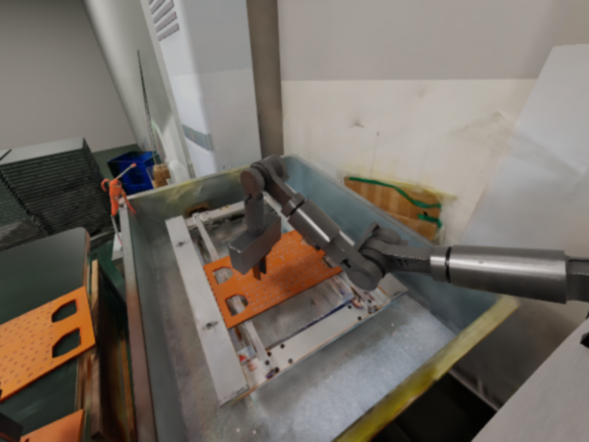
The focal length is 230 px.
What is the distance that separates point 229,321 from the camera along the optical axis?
61.4 centimetres

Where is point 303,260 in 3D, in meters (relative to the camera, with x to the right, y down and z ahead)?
(0.013, 0.134, 0.800)

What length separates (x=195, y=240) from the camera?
98.9 centimetres

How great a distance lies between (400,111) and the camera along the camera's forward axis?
2.956 ft

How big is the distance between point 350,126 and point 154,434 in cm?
116.2

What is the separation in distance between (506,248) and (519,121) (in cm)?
43.8

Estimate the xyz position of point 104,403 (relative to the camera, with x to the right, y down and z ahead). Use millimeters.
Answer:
(-410, 389, 445)

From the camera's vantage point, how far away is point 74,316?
21.76 inches

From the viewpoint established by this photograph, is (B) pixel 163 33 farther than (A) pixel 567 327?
Yes

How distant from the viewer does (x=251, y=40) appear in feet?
3.64

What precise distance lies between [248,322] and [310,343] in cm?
17.1

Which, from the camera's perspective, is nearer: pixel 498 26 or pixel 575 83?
pixel 575 83

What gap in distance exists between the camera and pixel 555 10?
1.922 ft

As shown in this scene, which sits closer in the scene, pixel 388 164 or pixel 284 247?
pixel 284 247

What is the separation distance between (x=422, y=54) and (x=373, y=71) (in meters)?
0.17

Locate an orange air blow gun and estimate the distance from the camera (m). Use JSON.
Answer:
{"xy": [116, 189], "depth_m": 0.764}

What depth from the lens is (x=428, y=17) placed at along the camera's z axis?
0.74m

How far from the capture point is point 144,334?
0.49 metres
